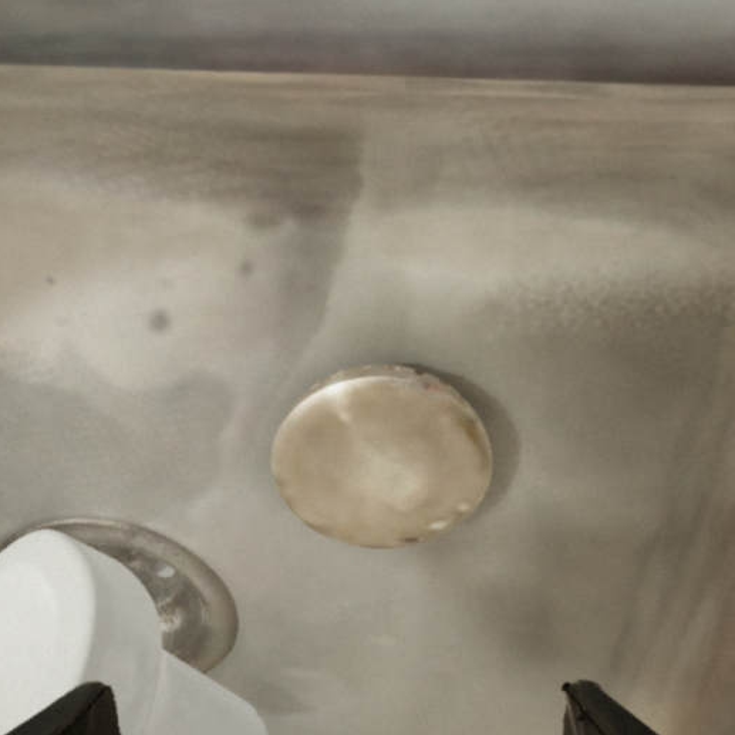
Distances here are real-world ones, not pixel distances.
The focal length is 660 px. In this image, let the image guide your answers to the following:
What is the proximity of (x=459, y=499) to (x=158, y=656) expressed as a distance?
86mm

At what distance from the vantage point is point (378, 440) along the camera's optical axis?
0.164m

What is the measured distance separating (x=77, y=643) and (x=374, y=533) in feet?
0.250

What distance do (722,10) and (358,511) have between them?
165mm

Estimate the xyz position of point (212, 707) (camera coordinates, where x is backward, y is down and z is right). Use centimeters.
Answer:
(-20.3, 10.4, -4.7)

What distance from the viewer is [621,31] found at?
0.78 inches

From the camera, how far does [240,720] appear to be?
212mm

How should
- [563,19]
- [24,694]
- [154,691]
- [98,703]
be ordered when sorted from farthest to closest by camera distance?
[24,694], [154,691], [98,703], [563,19]

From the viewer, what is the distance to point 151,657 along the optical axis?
165 mm

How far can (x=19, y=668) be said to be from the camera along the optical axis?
0.210 metres

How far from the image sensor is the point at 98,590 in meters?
0.167

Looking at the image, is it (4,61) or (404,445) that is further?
(404,445)

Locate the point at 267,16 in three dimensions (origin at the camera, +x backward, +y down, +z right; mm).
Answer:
(-20, -11, -3)

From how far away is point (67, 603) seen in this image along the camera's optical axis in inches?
6.60

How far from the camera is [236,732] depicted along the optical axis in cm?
20.7

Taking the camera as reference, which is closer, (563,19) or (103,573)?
(563,19)

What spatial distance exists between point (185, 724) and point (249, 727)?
0.108ft

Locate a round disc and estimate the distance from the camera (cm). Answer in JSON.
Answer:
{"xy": [373, 486], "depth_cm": 17.1}
